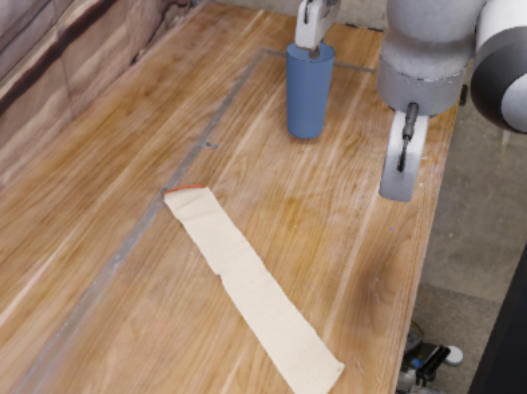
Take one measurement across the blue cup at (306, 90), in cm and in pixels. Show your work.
Real size ~ 7.9 cm
Opposite edges: (286, 90), (329, 90)
Apparent size = 329 - 286 = 43 px
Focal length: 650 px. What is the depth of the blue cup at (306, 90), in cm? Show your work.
Distance from the camera = focal length * real size / apparent size = 650 * 7.9 / 43 = 119.4 cm
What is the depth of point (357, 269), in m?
1.041
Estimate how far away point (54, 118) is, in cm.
123.3
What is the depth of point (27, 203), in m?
1.107
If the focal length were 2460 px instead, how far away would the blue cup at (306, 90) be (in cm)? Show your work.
Distance from the camera = focal length * real size / apparent size = 2460 * 7.9 / 43 = 452.0 cm
